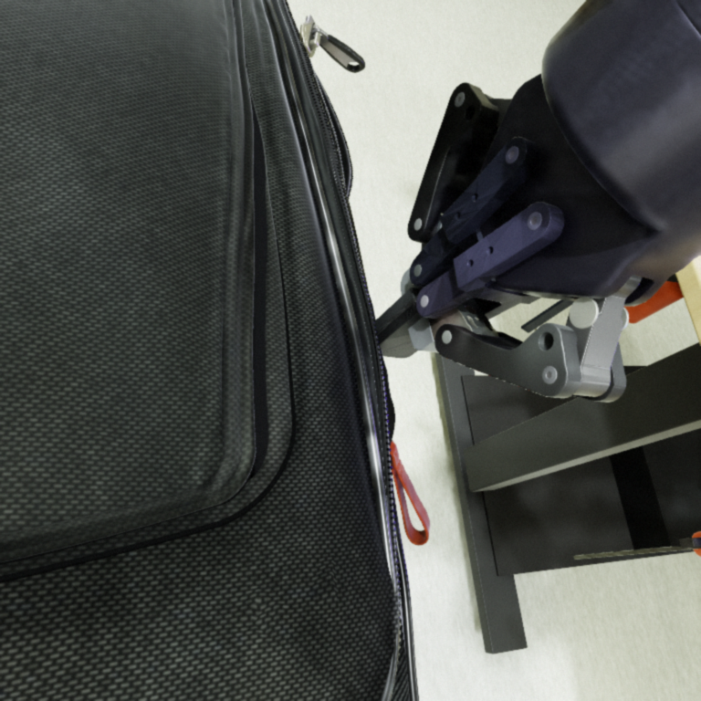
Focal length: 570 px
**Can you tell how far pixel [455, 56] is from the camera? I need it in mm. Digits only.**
1694

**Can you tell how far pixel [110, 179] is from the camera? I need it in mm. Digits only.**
181

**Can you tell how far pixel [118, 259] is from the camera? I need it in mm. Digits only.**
170

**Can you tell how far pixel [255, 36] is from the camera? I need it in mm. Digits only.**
292

